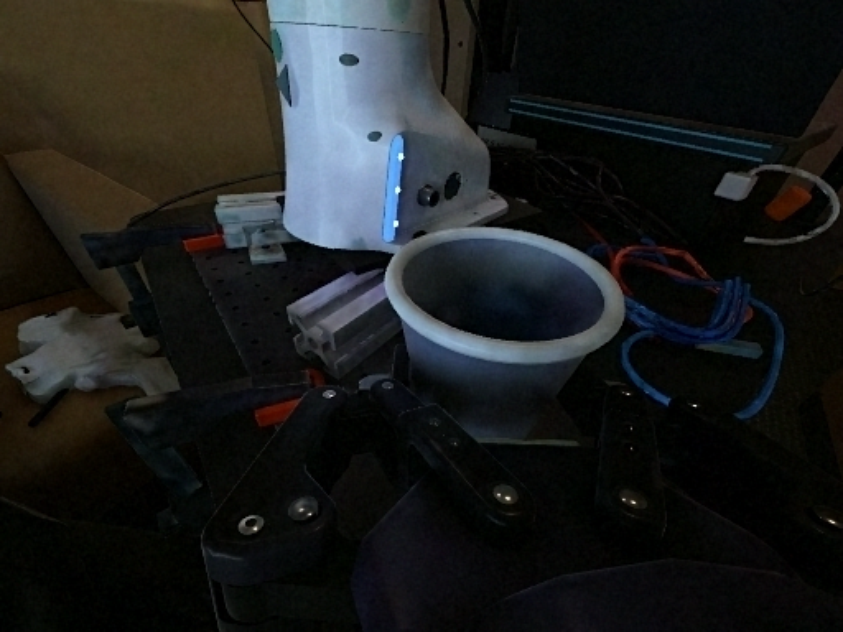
Operator: Left or right: which way must the jaws travel to line up with the blue cable at column 773, row 371?
Robot: Right.
Operator: Quick one: in the hand's frame, is the blue cable at column 773, row 371 up or down from the tool line, and how far?
Robot: 2.2 inches down.
Operator: how far do the fingers have to go forward to get to the blue cable at column 773, row 371
Robot: 3.7 inches.
